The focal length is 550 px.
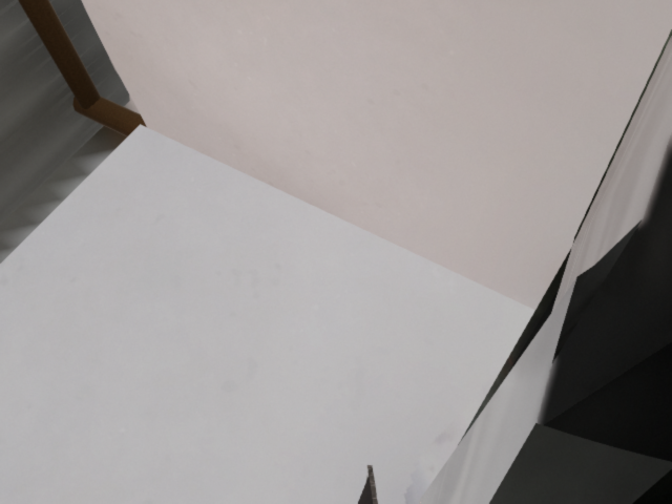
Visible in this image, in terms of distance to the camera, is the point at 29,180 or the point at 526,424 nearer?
the point at 526,424

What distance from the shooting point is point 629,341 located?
0.035 meters

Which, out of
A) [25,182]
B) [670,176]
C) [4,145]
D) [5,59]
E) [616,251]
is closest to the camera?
[616,251]

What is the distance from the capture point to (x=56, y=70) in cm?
140.1

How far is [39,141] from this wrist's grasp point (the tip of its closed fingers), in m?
1.628

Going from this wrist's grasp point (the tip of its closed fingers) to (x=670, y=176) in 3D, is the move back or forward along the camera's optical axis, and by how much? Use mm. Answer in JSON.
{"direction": "back", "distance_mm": 44}

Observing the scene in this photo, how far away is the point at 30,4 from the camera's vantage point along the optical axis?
3.965 ft

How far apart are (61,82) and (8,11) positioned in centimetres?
21.5

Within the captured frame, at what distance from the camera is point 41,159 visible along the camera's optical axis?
147.4 cm

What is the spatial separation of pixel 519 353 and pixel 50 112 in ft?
5.053

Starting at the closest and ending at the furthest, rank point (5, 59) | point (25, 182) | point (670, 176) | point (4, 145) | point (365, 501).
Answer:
1. point (670, 176)
2. point (365, 501)
3. point (5, 59)
4. point (4, 145)
5. point (25, 182)

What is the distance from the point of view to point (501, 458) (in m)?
0.022

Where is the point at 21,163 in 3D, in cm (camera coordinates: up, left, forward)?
(23.3, 82.4, 143.7)

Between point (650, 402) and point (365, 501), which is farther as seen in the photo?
point (365, 501)

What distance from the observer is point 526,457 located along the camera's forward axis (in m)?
0.018

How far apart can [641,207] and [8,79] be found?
157.3 cm

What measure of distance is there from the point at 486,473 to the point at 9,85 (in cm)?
157.4

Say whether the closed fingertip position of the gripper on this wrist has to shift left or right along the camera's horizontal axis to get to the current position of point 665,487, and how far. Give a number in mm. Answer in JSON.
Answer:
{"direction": "right", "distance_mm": 219}

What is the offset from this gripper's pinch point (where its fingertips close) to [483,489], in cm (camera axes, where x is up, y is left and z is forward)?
(2.5, 0.9, -6.2)

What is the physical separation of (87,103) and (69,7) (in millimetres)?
234

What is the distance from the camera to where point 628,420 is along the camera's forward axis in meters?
0.019

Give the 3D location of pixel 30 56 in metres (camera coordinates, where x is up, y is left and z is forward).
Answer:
(0.477, 0.744, 1.337)

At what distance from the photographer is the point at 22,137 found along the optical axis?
1.413 metres

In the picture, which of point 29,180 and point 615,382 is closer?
point 615,382

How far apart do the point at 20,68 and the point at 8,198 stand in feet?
1.107

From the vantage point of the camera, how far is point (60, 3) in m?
1.326

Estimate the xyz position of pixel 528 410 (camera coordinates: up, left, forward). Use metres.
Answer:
(-0.005, -0.006, 0.018)
